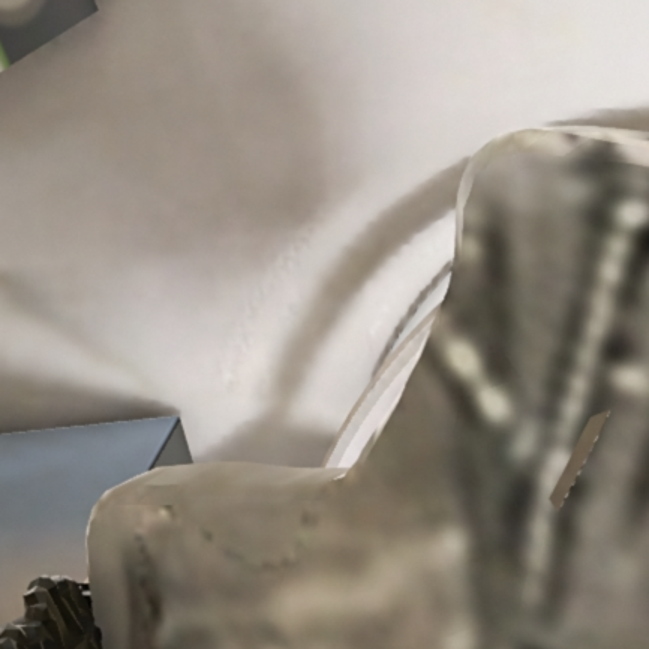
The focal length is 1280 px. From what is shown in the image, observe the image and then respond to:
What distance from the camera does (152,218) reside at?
0.575 ft

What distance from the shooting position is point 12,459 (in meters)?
0.184

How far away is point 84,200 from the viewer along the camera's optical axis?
176 mm

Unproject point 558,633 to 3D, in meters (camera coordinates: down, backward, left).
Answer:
(0.017, -0.072, -0.013)

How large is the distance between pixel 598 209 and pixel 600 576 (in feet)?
0.069

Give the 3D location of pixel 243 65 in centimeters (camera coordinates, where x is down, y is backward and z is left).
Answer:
(-3.3, -16.4, 1.0)

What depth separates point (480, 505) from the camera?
7.4 cm

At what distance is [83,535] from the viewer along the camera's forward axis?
16.1 cm

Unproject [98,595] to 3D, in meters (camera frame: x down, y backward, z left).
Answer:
(0.018, -0.088, 0.015)

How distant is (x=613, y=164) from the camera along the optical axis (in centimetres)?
6.3

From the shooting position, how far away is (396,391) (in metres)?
0.154

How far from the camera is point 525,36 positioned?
6.11 inches

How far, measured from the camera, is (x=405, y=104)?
0.162 m
